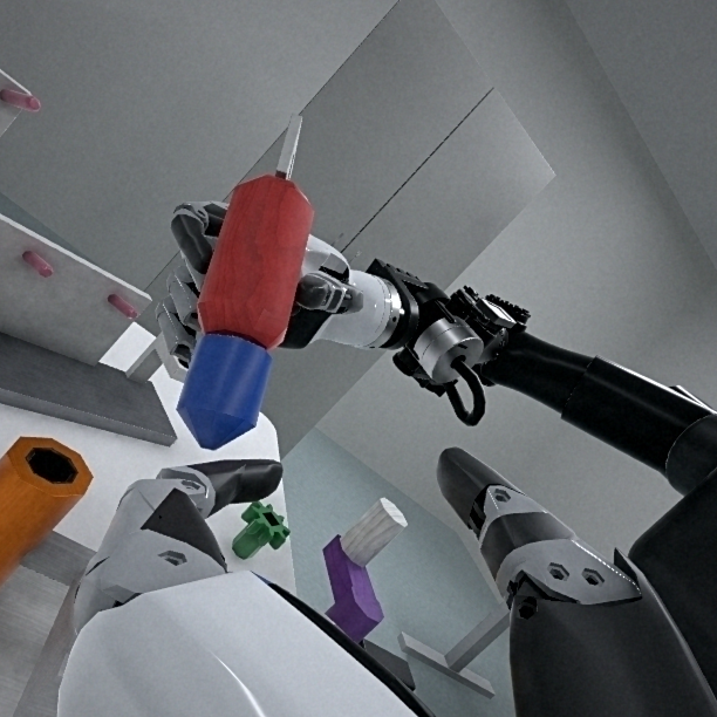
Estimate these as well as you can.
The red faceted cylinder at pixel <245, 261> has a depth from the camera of 0.196 meters.
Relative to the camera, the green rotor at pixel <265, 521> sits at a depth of 0.426 meters.
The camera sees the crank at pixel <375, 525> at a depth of 0.233 meters.
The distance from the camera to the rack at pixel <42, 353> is 0.438 meters.
